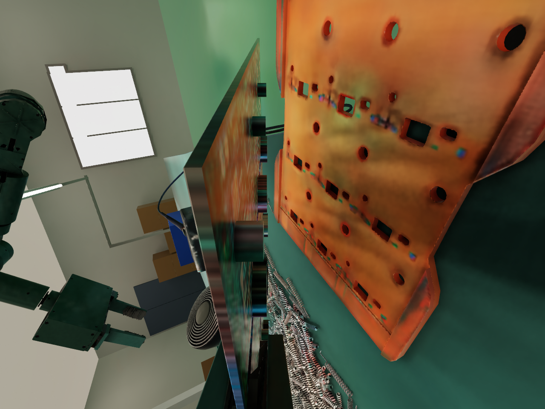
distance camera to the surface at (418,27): 108 millimetres
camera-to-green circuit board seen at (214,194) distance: 22 millimetres
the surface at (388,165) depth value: 140 millimetres
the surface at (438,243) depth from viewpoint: 128 millimetres
